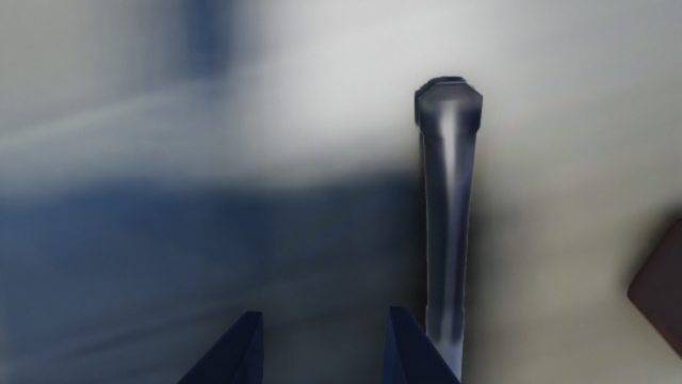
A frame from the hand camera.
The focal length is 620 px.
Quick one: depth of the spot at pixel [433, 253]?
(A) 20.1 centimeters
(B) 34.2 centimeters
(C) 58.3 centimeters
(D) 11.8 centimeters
D
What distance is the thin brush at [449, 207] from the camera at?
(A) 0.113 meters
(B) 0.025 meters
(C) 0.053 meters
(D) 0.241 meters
A
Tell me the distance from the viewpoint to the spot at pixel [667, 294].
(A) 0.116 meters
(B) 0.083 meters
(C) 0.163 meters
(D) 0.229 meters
A
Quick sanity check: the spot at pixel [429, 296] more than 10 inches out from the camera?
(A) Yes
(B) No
B
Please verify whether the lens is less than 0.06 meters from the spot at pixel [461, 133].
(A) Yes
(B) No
B
